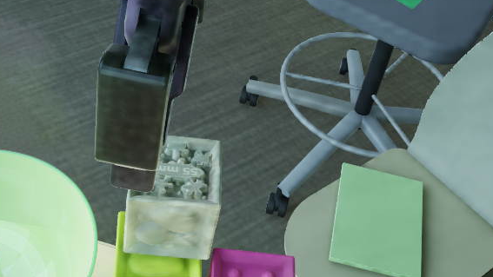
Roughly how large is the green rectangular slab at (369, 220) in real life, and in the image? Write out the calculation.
Real span ~ 17.3 cm
Edges: (334, 216), (421, 228)
Apparent span = sqrt((421 - 334)**2 + (228 - 216)**2) = 88 px
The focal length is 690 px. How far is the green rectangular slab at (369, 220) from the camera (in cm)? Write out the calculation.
Distance from the camera = focal length * real span / apparent span = 690 * 17.3 / 88 = 135.6 cm
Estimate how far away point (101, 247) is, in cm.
50.4
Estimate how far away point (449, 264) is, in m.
1.318
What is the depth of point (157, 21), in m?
0.289
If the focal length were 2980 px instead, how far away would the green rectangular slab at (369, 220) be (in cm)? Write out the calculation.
Distance from the camera = focal length * real span / apparent span = 2980 * 17.3 / 88 = 585.8 cm
